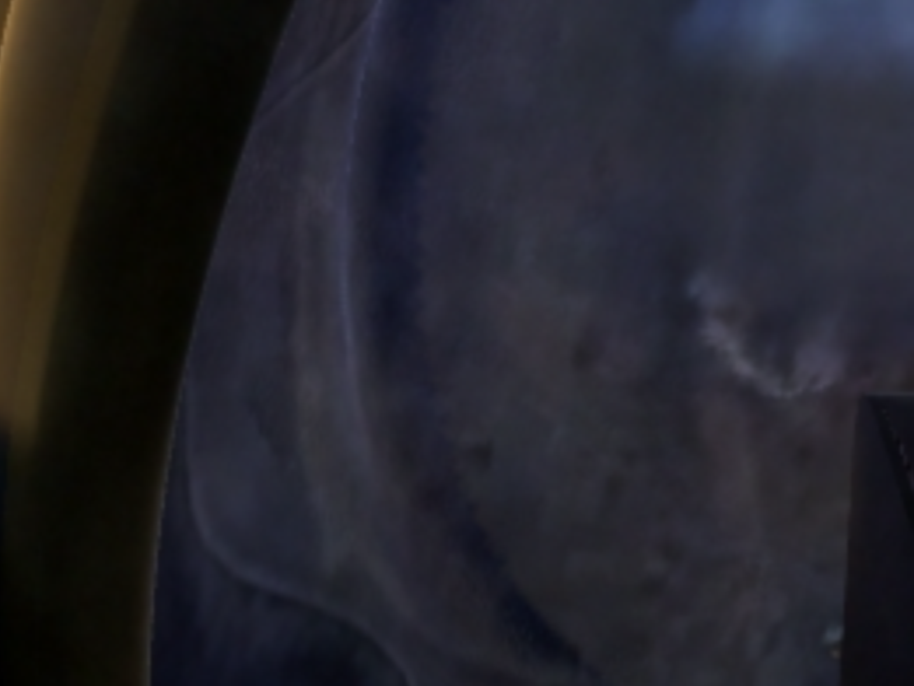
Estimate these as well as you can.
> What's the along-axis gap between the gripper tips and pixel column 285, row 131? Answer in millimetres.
approximately 12 millimetres
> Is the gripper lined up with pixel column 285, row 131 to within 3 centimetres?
yes
